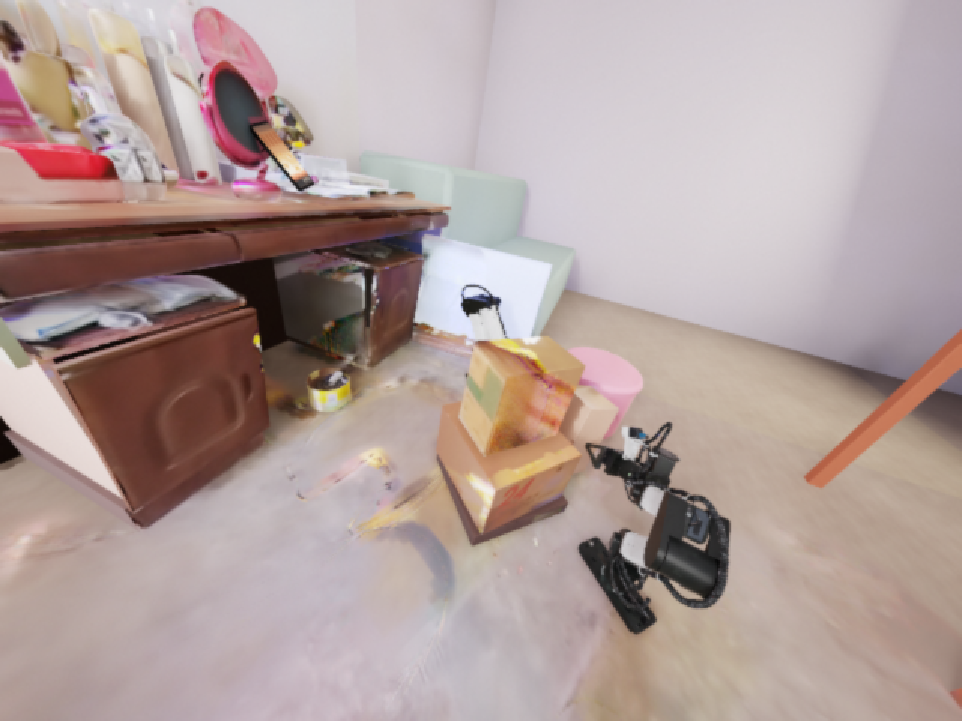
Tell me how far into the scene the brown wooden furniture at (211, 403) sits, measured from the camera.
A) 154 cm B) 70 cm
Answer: B) 70 cm
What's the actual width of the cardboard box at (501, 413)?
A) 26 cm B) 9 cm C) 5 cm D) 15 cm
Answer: A) 26 cm
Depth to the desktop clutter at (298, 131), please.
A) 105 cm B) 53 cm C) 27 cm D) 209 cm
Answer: A) 105 cm
